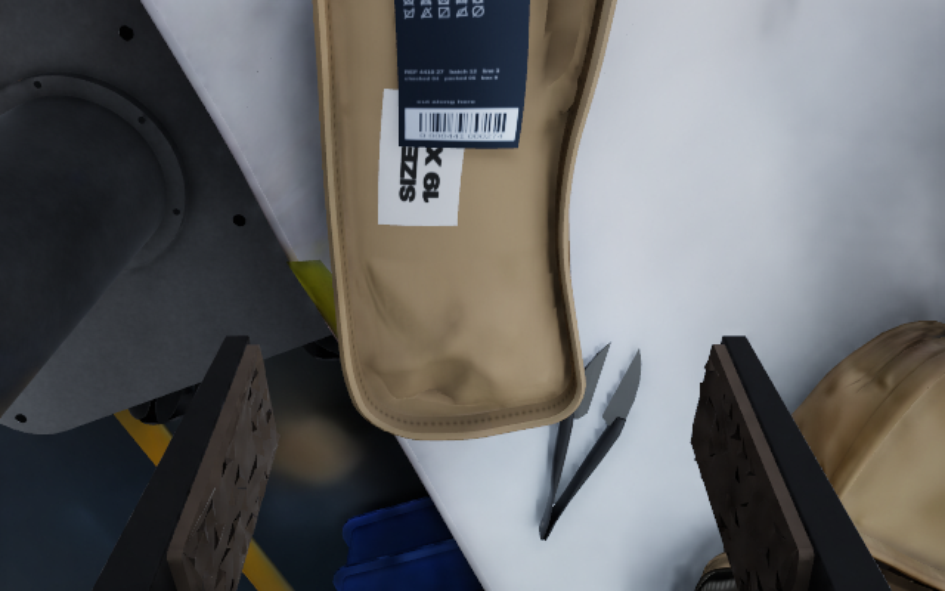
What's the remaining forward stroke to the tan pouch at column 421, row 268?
9.4 cm
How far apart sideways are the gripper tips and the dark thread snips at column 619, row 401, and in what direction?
Right: 5.8 cm
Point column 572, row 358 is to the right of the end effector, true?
Yes
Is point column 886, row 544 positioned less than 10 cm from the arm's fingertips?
No
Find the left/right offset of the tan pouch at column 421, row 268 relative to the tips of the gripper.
Left: 1.8 cm
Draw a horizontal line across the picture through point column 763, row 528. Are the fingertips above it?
Yes
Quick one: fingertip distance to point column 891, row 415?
18.1 cm
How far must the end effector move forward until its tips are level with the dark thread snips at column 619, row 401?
13.2 cm
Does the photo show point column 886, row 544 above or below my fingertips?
Below
